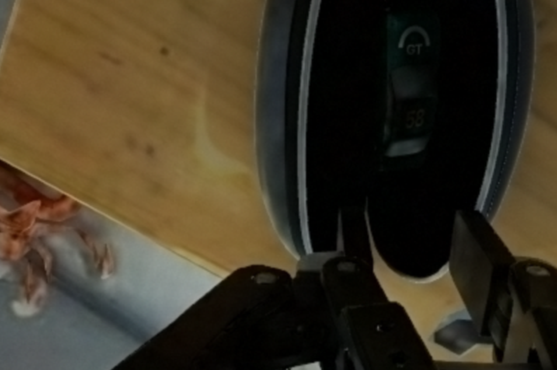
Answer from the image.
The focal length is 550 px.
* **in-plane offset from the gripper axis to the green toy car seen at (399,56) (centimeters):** 0.6 right, then 4.5 up
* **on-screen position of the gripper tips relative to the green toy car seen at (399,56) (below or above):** below
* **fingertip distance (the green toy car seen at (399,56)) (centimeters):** 8.6
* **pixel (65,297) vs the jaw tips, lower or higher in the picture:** lower
